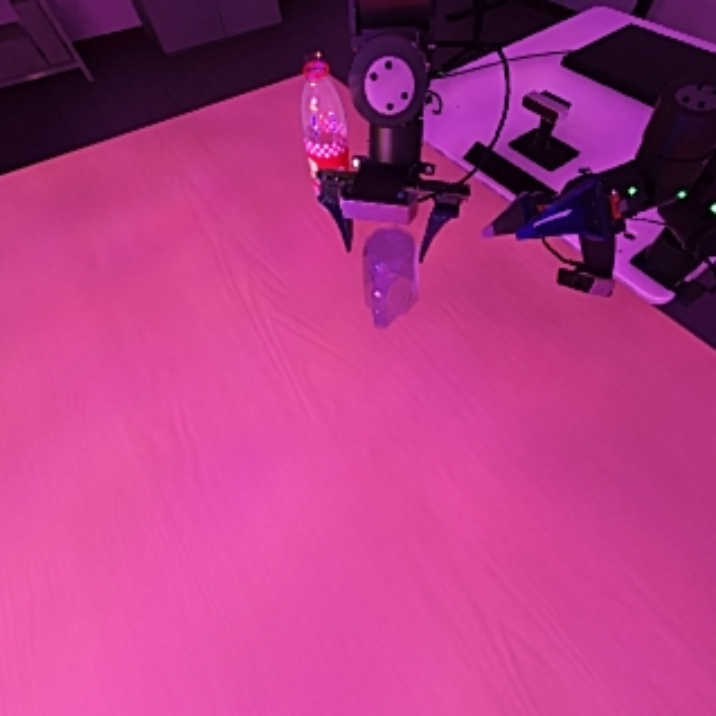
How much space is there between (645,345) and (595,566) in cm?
27.7

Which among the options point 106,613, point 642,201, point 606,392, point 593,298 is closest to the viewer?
point 642,201

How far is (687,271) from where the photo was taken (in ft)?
1.565

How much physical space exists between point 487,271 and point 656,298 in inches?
9.35

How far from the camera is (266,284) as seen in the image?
0.553m

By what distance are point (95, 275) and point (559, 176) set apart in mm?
780

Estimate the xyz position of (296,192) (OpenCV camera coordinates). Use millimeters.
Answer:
(-105, -302, 642)

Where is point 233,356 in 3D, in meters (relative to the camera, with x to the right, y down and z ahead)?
(-0.157, -0.010, 0.503)

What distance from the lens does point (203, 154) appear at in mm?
712

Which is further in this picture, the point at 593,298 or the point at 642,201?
the point at 593,298

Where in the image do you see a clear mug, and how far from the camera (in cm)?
(381,296), 42.9 cm

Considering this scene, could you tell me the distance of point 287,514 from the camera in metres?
0.415

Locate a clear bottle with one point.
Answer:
[329, 115]

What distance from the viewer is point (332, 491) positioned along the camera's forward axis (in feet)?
1.376

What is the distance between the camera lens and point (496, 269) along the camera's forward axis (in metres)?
0.531

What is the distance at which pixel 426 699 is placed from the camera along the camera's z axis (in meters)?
0.342

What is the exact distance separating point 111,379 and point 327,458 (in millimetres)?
295

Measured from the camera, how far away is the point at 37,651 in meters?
0.388

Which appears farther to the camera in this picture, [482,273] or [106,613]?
[482,273]
